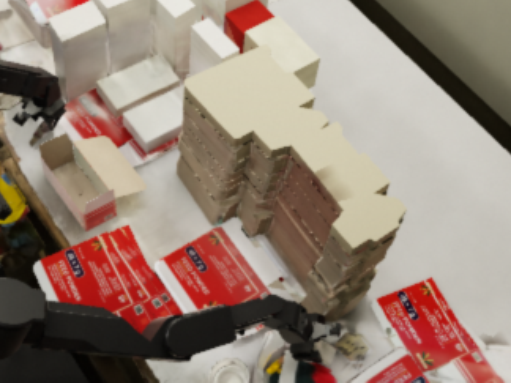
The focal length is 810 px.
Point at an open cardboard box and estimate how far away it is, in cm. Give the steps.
Location: (67, 177)
Endpoints: (61, 135), (116, 208)
Apparent size = sqrt((116 - 61)^2 + (208 - 135)^2) = 91 px
Real size ≈ 25.3 cm
Distance from the camera = focal length * real size / apparent size = 810 * 25.3 / 91 = 225.2 cm
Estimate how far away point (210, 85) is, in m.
2.08
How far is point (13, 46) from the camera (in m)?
2.53
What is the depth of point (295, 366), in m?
2.06
